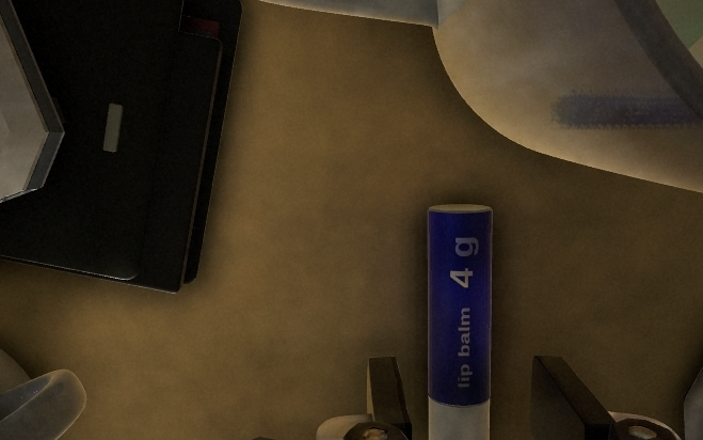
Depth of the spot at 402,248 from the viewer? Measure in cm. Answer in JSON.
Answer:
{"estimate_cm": 18.4}
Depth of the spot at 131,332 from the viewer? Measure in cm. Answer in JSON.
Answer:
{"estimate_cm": 18.7}
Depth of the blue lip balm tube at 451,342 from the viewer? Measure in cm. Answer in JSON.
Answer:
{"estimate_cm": 17.0}
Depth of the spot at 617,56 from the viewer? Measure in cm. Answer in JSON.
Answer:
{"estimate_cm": 6.5}
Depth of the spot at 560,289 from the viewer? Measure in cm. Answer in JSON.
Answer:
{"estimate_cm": 18.6}
